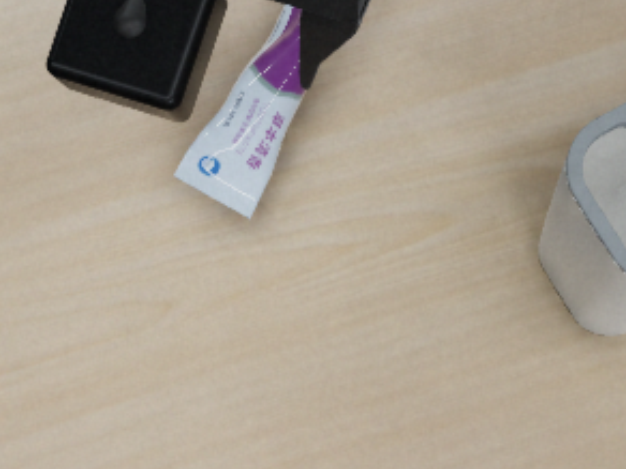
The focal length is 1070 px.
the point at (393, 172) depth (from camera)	55 cm
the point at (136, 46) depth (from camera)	31 cm
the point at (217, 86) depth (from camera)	57 cm
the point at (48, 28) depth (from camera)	59 cm
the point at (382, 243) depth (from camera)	54 cm
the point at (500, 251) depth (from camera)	53 cm
